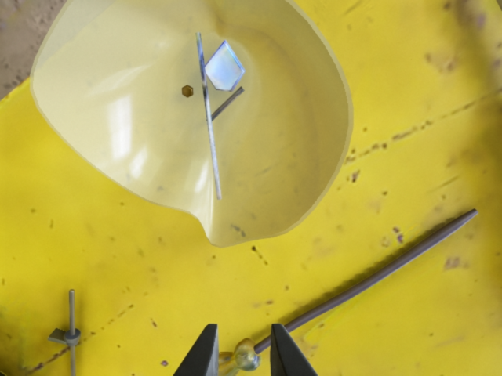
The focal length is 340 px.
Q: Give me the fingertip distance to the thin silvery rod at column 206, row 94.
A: 4.0 inches
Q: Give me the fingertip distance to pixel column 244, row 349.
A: 4.0 inches
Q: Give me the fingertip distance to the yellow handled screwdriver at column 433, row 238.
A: 4.4 inches
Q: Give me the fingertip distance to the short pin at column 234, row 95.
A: 4.0 inches
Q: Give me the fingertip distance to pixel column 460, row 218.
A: 4.9 inches
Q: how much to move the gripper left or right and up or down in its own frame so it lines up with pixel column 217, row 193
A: left: 0.5 inches and up: 0.7 inches
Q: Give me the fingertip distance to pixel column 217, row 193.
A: 3.0 inches
